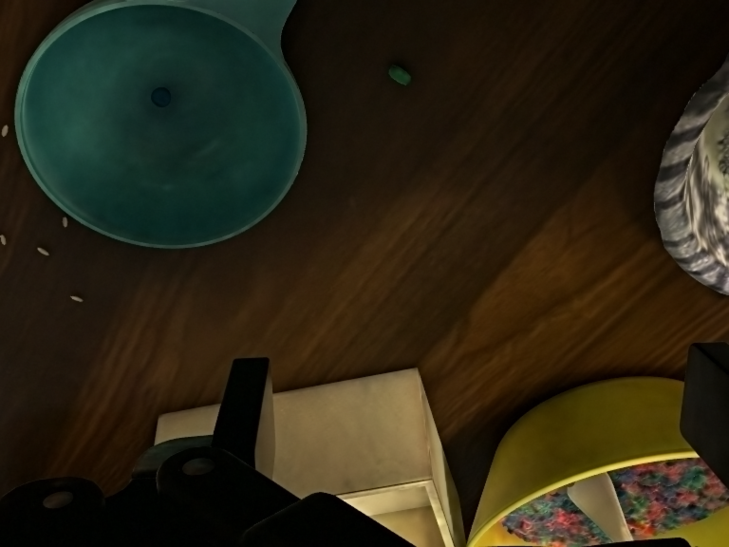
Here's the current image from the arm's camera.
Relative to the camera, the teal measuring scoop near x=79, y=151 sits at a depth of 25.1 cm.
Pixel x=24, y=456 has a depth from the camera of 41.3 cm.
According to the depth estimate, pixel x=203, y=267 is 32.3 cm from the camera.
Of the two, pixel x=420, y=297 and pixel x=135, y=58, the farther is pixel x=420, y=297.
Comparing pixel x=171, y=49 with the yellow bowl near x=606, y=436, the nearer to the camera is pixel x=171, y=49.
